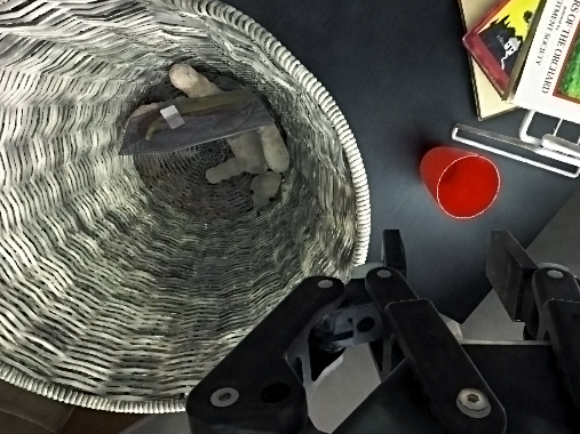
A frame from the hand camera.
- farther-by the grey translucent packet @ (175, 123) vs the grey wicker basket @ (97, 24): 0.177 meters
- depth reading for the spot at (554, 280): 0.107 meters
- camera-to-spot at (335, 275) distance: 0.299 meters
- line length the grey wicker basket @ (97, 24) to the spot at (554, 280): 0.275 meters
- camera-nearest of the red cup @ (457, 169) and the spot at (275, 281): the spot at (275, 281)
